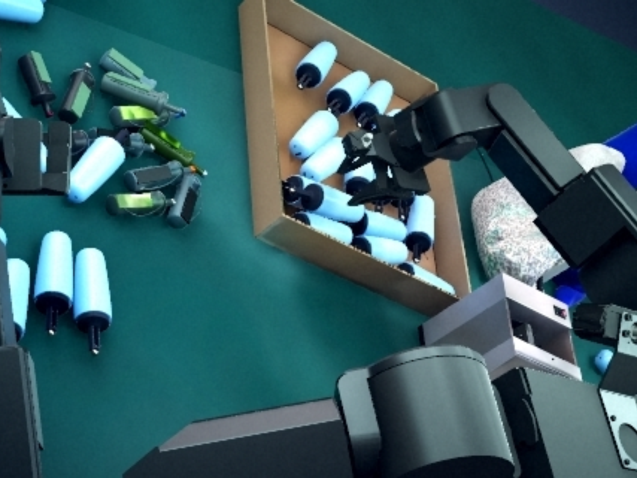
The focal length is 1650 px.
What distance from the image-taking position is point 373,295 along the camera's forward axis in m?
2.191

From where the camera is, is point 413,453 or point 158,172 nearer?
point 413,453

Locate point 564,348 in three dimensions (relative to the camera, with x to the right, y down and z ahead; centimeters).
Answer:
(32.5, 14.5, 217.3)

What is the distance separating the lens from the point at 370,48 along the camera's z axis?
2.398 m

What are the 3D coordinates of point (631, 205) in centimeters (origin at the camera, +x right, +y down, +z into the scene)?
(36.5, -3.9, 191.9)

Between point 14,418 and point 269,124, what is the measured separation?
91.1 cm

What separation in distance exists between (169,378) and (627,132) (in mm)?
944

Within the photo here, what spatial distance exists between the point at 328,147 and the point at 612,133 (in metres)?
0.885

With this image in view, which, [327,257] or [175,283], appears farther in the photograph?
[327,257]

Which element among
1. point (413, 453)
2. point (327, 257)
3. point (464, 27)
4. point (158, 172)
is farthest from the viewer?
point (464, 27)

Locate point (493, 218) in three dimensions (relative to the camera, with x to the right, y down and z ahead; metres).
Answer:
(0.252, -0.029, 2.375)

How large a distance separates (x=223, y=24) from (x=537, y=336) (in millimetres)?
602

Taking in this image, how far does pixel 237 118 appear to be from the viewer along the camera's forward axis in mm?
2177

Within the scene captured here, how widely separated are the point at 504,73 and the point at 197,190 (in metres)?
0.911

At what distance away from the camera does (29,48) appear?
1.957 metres

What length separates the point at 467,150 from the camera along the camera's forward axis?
1983mm

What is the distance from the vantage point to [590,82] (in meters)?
2.982

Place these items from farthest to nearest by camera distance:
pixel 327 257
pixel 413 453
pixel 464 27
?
pixel 464 27, pixel 327 257, pixel 413 453

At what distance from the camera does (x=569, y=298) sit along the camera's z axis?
2503mm

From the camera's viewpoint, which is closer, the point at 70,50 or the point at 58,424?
the point at 58,424

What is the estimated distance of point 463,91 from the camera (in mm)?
1973

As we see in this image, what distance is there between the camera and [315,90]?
2334 mm

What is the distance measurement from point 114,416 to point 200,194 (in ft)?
1.160
